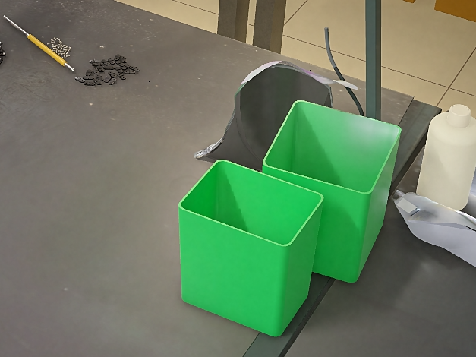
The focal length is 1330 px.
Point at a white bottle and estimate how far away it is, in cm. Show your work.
Position in the image: (444, 157)
Edge pixels: (423, 154), (475, 166)
Span in pixels = sqrt((475 - 423)**2 + (166 - 154)**2) = 53 px
Real span ~ 9.4 cm
Depth = focal length * real span / span in pixels = 1330 * 9.4 / 53 = 235.9 cm
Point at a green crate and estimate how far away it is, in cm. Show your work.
Position in the image: (257, 250)
Edge pixels: (219, 315), (269, 175)
Span in pixels = sqrt((269 - 219)**2 + (315 - 175)**2) = 149 px
Real span ~ 23.9 cm
Depth = focal length * real span / span in pixels = 1330 * 23.9 / 149 = 213.3 cm
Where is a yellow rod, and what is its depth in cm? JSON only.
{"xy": [55, 55], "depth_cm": 268.3}
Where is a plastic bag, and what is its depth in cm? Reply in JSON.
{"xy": [446, 234], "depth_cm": 223.9}
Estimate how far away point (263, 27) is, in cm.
312.1
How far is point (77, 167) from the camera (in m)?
2.423
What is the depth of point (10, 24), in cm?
278.1
